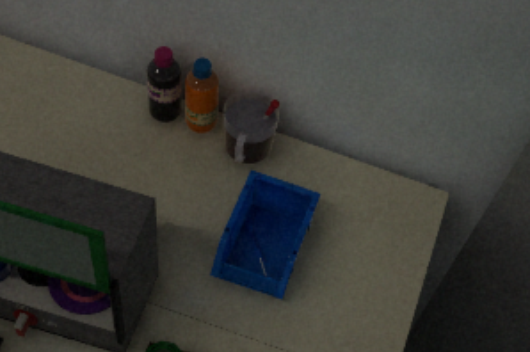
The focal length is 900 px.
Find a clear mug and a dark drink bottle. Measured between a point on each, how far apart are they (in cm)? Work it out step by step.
Clear mug: at (260, 132), depth ≈ 153.2 cm
Dark drink bottle: at (168, 84), depth ≈ 150.6 cm
Gap in the image plane ≈ 17.0 cm
Depth gap = 153.2 - 150.6 = 2.6 cm
Total distance = √(gap in the image plane² + depth gap²) = √(17.0² + 2.6²) = 17.2 cm
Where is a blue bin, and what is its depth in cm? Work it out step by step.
Position in the image: (285, 223)
Edges: (246, 287), (282, 181)
Size in pixels = √((282 - 246)² + (287 - 181)²) = 112 px
Real size ≈ 18.4 cm
Distance = focal length × real size / size in pixels = 900 × 18.4 / 112 = 147.9 cm
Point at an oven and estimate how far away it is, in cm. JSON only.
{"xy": [40, 233], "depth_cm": 108.3}
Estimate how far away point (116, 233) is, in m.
1.212
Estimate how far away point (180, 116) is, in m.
1.611
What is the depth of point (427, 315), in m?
2.041
